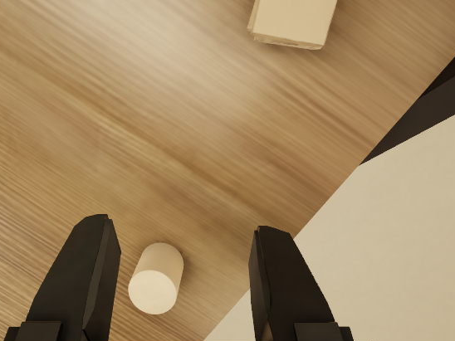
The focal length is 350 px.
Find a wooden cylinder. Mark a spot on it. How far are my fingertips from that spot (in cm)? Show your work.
Where the fingertips would meet: at (183, 230), depth ≈ 12.4 cm
Wooden cylinder: at (167, 271), depth ≈ 20.0 cm
Ahead = object depth − fingertip depth = 20.0 − 12.4 = 7.6 cm
Right of the fingertips ≈ -1.1 cm
Down from the fingertips ≈ 3.8 cm
Total distance = √(ahead² + right² + down²) = √(7.6² + (-1.1)² + 3.8²) = 8.6 cm
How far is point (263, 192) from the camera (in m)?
0.209
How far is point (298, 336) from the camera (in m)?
0.084
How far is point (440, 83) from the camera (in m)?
0.176
